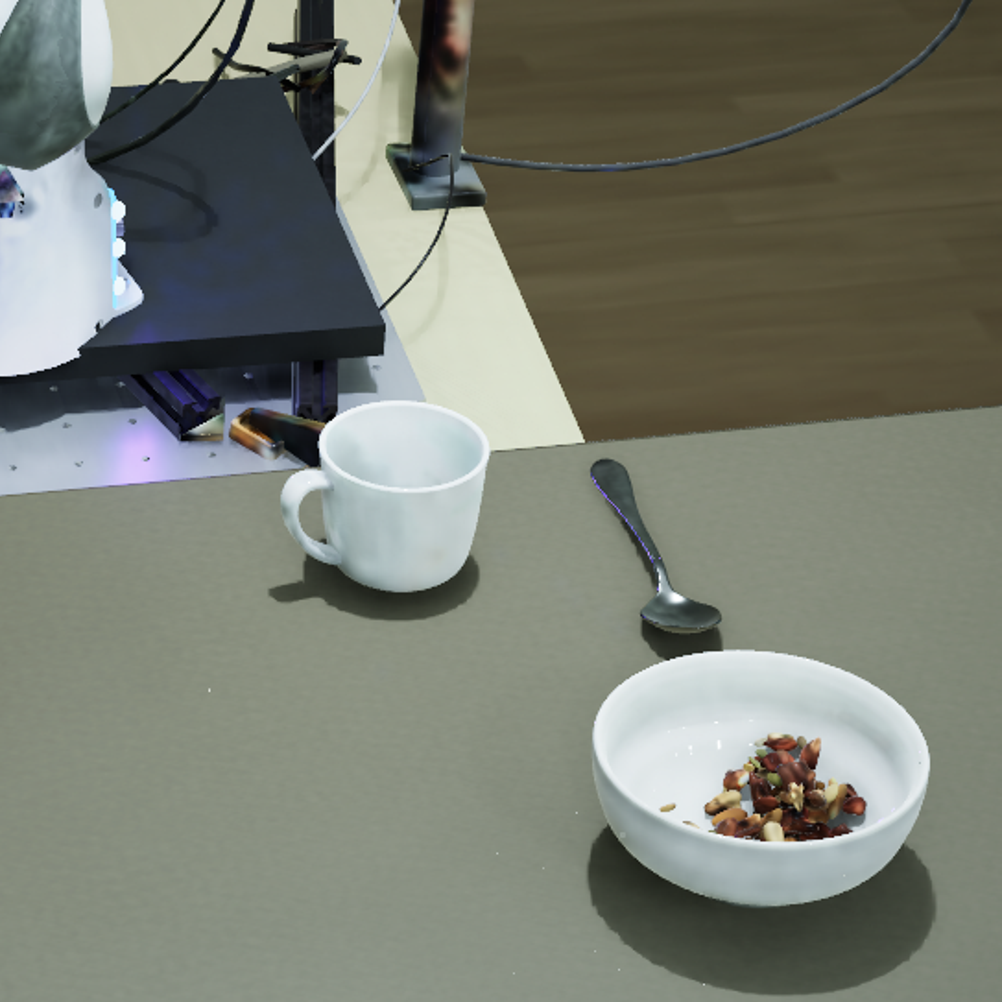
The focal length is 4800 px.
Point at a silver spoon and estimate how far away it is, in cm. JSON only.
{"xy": [613, 484], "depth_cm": 264.8}
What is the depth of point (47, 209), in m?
2.73
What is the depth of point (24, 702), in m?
2.47
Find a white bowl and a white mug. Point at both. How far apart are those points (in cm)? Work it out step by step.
White bowl: at (746, 700), depth ≈ 240.2 cm
White mug: at (401, 477), depth ≈ 259.9 cm
Gap in the image plane ≈ 19.7 cm
Depth gap = 259.9 - 240.2 = 19.7 cm
Distance = √(gap in the image plane² + depth gap²) = √(19.7² + 19.7²) = 27.9 cm
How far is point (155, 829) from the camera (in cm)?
238.4
